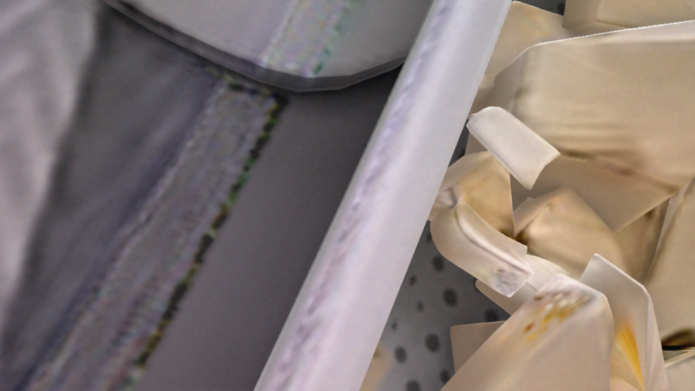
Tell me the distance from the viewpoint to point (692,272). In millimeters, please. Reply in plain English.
Relative to the camera, point (692,272) sits at a depth of 145 mm.
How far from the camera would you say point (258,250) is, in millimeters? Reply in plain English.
The distance between the lens and point (258,250) is 150 mm.
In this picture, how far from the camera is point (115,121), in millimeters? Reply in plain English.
Measured from the camera, point (115,121) is 147 mm away.
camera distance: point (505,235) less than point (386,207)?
No.
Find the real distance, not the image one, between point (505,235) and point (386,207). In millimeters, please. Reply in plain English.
The distance from point (505,235) to point (386,207) is 42 mm.
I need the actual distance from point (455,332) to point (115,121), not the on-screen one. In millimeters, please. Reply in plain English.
The estimated distance from point (115,121) to point (455,332) is 102 mm.
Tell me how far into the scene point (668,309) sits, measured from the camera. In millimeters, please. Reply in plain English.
The camera depth at point (668,309) is 144 mm.
